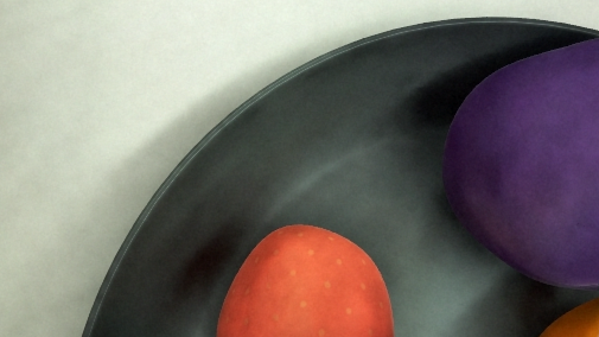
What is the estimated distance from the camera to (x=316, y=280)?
0.123m

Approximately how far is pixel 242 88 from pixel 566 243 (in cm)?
11.2

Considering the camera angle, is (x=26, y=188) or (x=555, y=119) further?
(x=26, y=188)

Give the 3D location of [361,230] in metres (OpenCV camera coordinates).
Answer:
(0.021, 0.021, 0.172)

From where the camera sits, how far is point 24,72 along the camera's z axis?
0.570 ft

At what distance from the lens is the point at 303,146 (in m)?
0.168

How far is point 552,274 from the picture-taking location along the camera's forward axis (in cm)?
13.3

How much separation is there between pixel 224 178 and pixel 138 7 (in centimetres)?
7.5

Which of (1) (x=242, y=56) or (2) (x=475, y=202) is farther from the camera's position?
(1) (x=242, y=56)

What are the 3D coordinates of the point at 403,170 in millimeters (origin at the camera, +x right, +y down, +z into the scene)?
(36, 1, 178)

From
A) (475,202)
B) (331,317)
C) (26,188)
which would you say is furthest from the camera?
(26,188)

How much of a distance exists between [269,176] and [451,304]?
0.074 metres

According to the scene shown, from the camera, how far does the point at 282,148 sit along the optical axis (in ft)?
0.540

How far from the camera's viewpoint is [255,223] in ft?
0.545

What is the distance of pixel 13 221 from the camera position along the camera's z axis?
164 millimetres

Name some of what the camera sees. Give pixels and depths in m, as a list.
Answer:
- purple plush eggplant (553,160): 0.125 m

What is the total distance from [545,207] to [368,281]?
0.151 feet

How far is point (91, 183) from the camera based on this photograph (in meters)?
0.170
